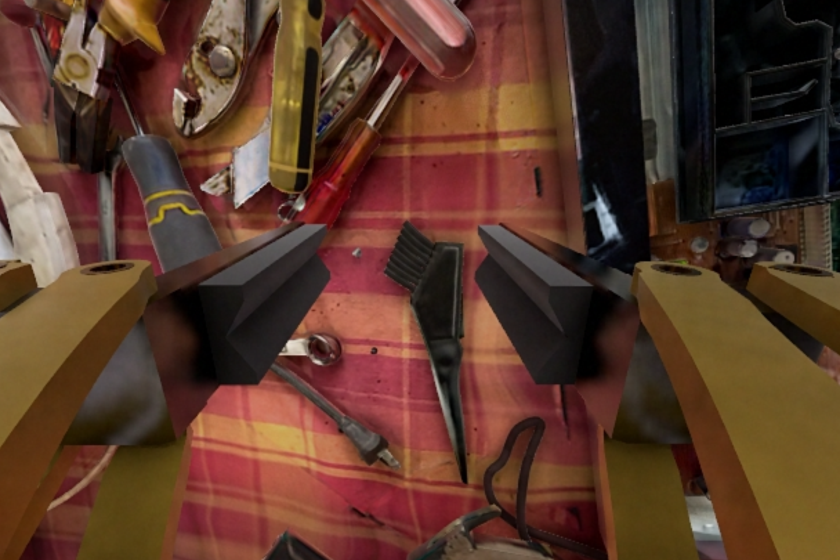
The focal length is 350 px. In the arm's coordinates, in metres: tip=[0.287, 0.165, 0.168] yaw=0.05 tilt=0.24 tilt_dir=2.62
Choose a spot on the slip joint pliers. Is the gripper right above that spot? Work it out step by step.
Slip joint pliers: at (234, 35)
Spot straight below the gripper: (430, 238)
Gap right in the image ≈ -0.104 m
Gap up in the image ≈ 0.105 m
Image right, in the arm's axes = (cos(yaw), sin(yaw)) = (cos(0.05), sin(0.05)) = (0.999, 0.050)
Image up, in the arm's axes = (-sin(yaw), cos(yaw)) = (-0.050, 0.999)
Move = gap right × image right + gap up × image up = -0.104 × (0.999, 0.050) + 0.105 × (-0.050, 0.999) = (-0.109, 0.100) m
New position = tip + move = (0.287, 0.165) + (-0.109, 0.100) = (0.178, 0.265) m
Distance to move = √((-0.109)² + 0.100²) = 0.148 m
Lined up (within 0.02 m)? 0.148 ≥ 0.02, so no
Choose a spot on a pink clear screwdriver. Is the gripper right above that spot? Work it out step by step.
Pink clear screwdriver: at (413, 10)
Spot straight below the gripper: (430, 238)
Gap right in the image ≈ -0.003 m
Gap up in the image ≈ 0.095 m
Image right, in the arm's axes = (cos(yaw), sin(yaw)) = (cos(0.05), sin(0.05)) = (0.999, 0.050)
Image up, in the arm's axes = (-sin(yaw), cos(yaw)) = (-0.050, 0.999)
Move = gap right × image right + gap up × image up = -0.003 × (0.999, 0.050) + 0.095 × (-0.050, 0.999) = (-0.008, 0.095) m
New position = tip + move = (0.287, 0.165) + (-0.008, 0.095) = (0.279, 0.260) m
Distance to move = √((-0.008)² + 0.095²) = 0.095 m
Lined up (within 0.02 m)? 0.095 ≥ 0.02, so no
